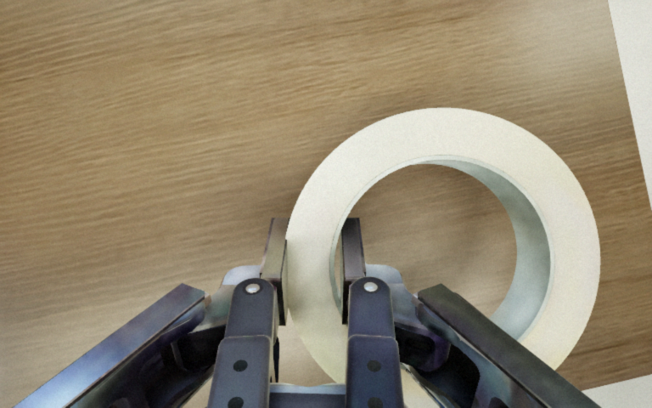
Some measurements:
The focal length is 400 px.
If you stretched a string from the point at (575,282) straight to the cream masking tape roll located at (551,304), how long would it be?
Answer:
about 1.2cm
What is the range offset of the point at (599,53) behind the point at (575,282)?
Answer:
about 7.1cm
What's the distance from my viewpoint to the point at (292,25)?
Answer:
about 21.2cm
camera to the cream masking tape roll located at (551,304) distance pls
Answer:
about 14.3cm
Please report the distance between the lens and the point at (519,46).
Answer:
about 21.3cm
What's the camera's distance to the point at (318,361)?
Answer:
about 14.3cm
